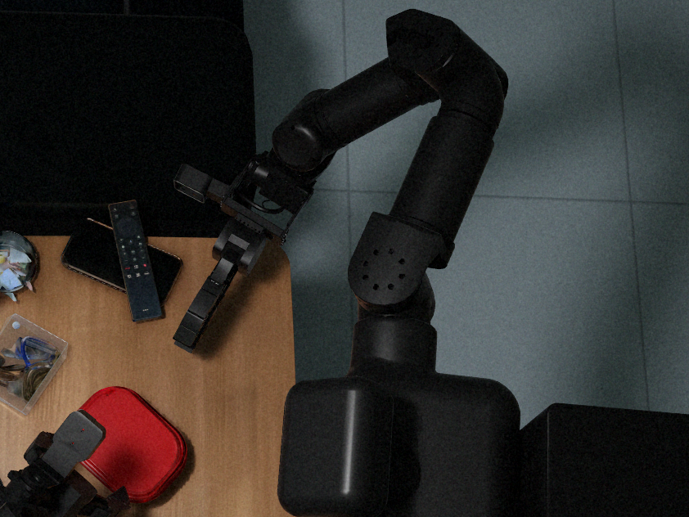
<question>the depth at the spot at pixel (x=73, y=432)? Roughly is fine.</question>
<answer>1.9 meters.</answer>
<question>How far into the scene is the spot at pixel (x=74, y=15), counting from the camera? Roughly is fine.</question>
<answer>2.5 meters.</answer>
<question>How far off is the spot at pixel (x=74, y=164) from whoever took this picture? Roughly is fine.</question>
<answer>2.4 meters.</answer>
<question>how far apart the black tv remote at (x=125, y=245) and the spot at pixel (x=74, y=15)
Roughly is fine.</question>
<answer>0.4 meters.</answer>
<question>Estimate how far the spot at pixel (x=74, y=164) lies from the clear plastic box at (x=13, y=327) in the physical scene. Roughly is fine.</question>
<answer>0.3 meters.</answer>
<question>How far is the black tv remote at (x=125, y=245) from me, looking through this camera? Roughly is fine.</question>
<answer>2.3 meters.</answer>
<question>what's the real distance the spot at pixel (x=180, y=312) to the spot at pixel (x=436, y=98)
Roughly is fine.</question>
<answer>0.5 meters.</answer>
